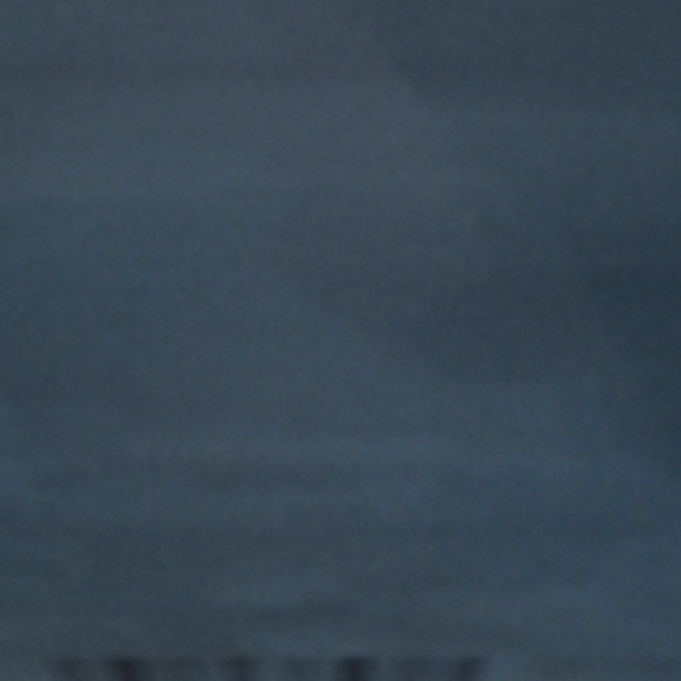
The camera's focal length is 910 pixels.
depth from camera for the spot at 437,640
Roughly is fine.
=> 5 cm
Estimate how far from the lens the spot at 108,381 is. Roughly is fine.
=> 3 cm
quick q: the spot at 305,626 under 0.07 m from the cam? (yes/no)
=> yes
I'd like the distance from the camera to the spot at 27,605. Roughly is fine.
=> 4 cm
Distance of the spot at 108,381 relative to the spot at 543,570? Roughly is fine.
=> 2 cm
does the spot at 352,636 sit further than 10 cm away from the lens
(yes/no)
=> no
